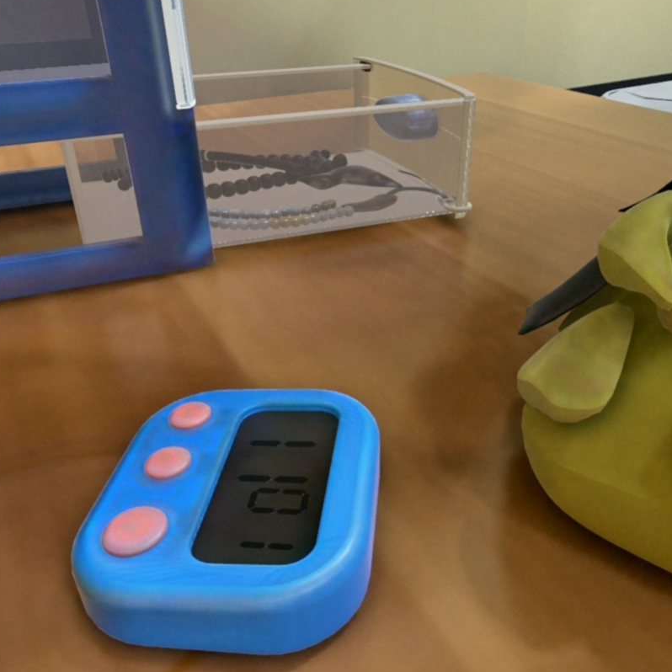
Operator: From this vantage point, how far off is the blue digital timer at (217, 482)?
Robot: ~0.148 meters
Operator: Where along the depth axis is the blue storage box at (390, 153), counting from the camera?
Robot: ~0.293 meters
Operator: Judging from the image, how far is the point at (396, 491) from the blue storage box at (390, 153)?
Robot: ~0.176 meters
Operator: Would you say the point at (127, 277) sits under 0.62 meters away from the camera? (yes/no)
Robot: yes
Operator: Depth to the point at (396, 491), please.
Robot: ~0.163 meters
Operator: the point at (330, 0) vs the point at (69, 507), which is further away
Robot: the point at (330, 0)
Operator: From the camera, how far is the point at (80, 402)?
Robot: ~0.200 meters
